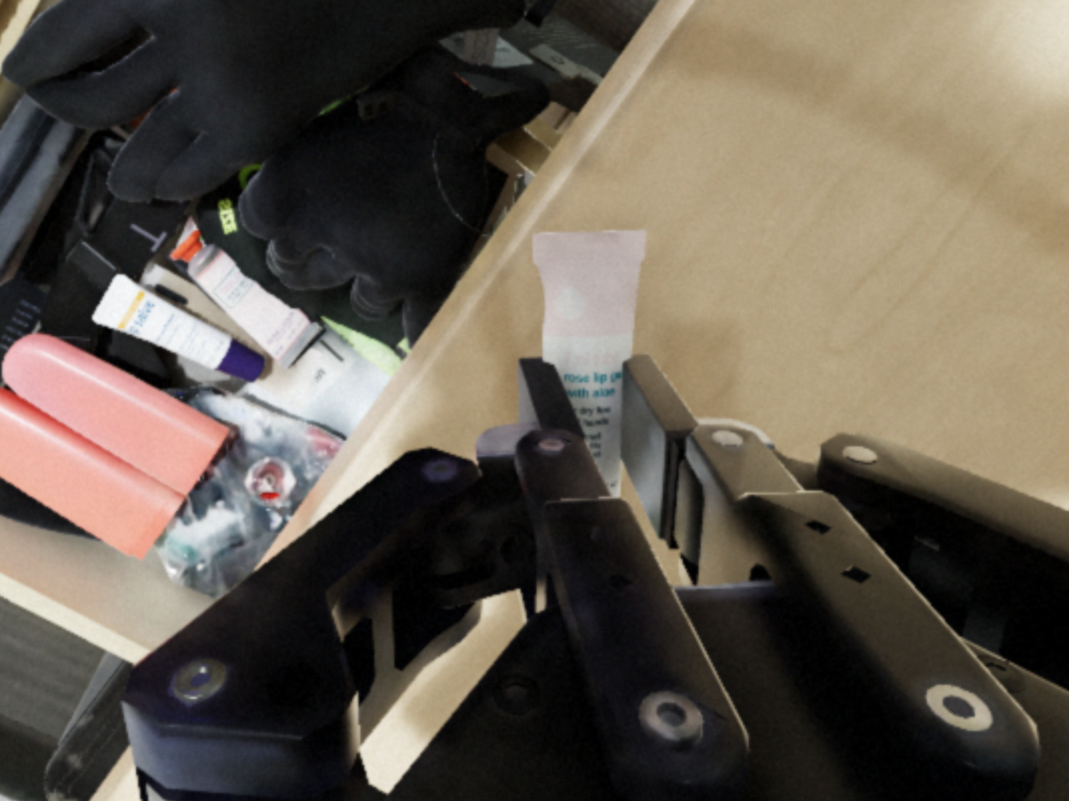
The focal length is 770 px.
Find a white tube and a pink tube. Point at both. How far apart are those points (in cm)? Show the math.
White tube: pixel (119, 313), depth ≈ 37.1 cm
Pink tube: pixel (257, 303), depth ≈ 38.9 cm
Difference across the image ≈ 6.2 cm
Depth difference = 38.9 - 37.1 = 1.8 cm
Straight-line distance = sqrt(difference across the image^2 + depth difference^2) = sqrt(6.2^2 + 1.8^2) = 6.5 cm
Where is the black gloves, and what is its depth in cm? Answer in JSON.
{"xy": [223, 19], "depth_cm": 27.4}
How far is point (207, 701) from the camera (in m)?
0.075
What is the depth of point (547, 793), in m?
0.068
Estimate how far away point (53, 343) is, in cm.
37.0
